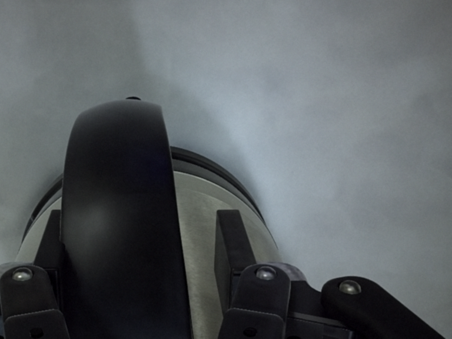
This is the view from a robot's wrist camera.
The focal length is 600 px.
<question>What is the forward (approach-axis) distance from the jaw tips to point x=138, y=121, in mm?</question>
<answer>Approx. 12 mm.</answer>
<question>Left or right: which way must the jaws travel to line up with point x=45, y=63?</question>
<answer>Left, that's it.</answer>
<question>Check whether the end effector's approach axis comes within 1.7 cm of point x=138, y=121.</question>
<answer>Nope</answer>
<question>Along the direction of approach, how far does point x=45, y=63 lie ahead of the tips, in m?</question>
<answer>0.180 m from the fingertips.</answer>
